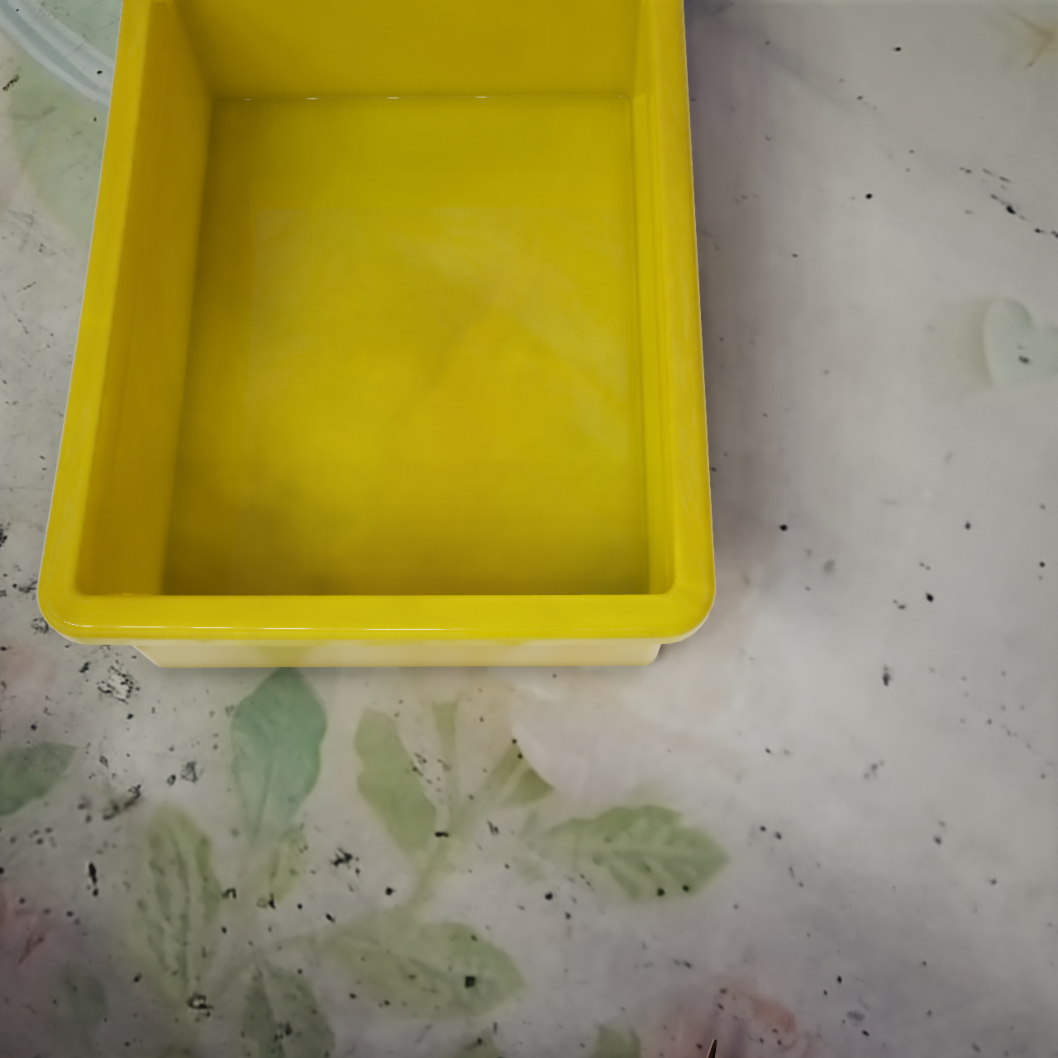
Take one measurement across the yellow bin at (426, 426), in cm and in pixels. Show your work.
Physical size ≈ 17.6 cm
Edge pixels: (77, 333), (701, 333)
Size in the image = 701 - 77 = 624 px
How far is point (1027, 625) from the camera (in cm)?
40.0
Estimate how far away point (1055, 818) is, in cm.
37.9
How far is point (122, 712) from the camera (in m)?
0.393
